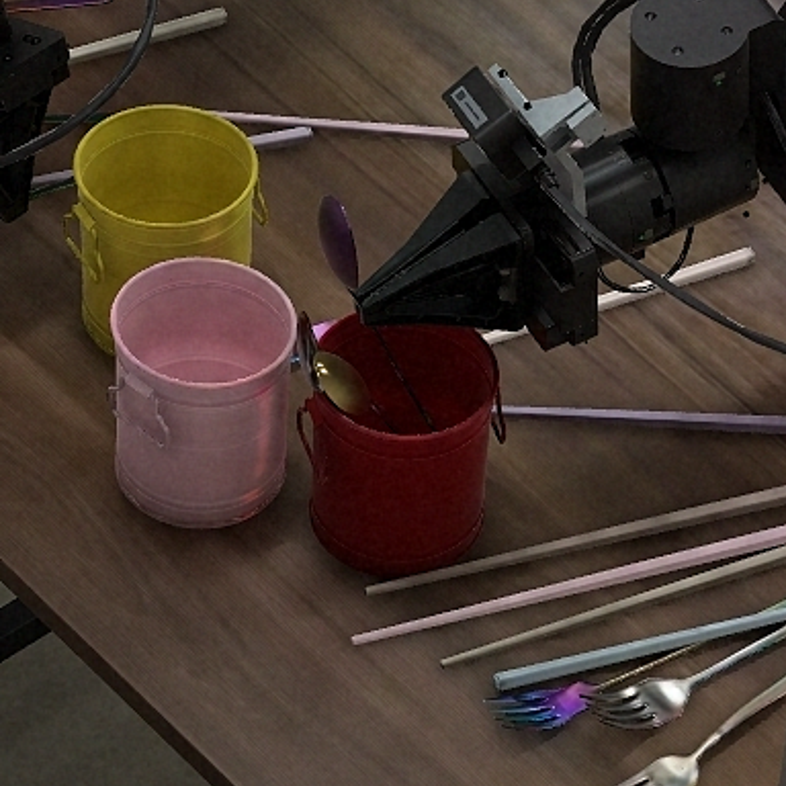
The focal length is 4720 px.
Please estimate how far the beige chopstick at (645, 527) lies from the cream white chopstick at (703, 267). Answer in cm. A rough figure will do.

19

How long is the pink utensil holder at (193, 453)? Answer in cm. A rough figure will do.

14

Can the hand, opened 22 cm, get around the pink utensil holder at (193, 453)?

yes

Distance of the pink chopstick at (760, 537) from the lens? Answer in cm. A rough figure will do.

238

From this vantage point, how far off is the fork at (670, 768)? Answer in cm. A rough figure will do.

229

